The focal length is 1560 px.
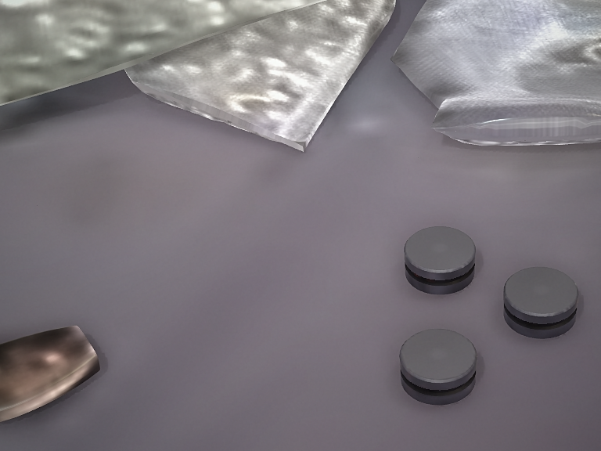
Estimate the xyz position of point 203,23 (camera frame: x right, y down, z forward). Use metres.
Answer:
(-0.054, -0.112, 0.867)

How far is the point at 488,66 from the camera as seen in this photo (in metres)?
0.857

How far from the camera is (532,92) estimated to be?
83.1 cm

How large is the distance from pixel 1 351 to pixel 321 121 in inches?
9.18

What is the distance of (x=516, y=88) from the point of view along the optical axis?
0.837 meters

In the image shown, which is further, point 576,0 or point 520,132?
point 576,0

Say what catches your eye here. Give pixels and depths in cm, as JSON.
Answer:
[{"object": "dark grey disc", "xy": [425, 256], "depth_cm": 74.0}]

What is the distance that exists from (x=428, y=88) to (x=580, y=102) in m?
0.087

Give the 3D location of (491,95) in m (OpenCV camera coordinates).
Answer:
(0.101, -0.069, 0.831)

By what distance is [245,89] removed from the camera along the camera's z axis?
2.842ft

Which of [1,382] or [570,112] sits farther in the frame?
[570,112]

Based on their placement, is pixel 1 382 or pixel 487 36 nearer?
pixel 1 382

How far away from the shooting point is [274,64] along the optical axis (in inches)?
34.66

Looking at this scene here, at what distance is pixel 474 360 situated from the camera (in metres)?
0.684

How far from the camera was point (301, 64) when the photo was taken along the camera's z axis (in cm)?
88.2

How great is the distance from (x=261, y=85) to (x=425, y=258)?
0.587 ft

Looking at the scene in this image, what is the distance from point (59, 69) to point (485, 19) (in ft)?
0.789

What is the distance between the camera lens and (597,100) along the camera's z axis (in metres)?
0.812
